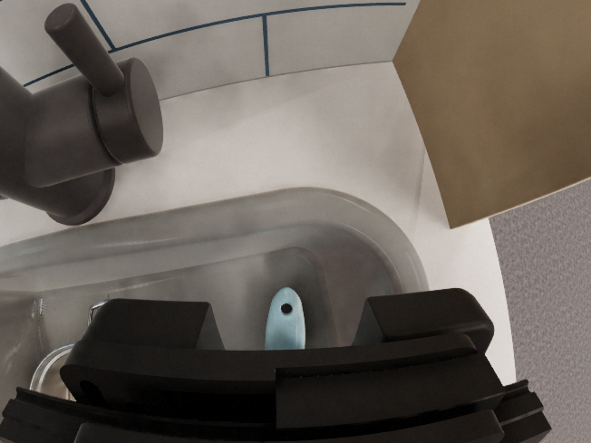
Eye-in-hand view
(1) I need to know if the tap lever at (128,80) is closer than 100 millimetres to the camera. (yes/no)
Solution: yes
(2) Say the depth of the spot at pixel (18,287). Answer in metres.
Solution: Somewhere near 0.135 metres.
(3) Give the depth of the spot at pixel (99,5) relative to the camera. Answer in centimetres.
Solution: I'd say 6.7 centimetres.
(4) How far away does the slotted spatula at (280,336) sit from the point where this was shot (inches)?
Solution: Depth: 5.8 inches.
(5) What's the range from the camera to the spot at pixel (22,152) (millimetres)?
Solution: The camera is 66 millimetres from the spot at pixel (22,152).
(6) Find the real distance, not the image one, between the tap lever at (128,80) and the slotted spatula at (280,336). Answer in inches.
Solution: Around 4.8 inches.
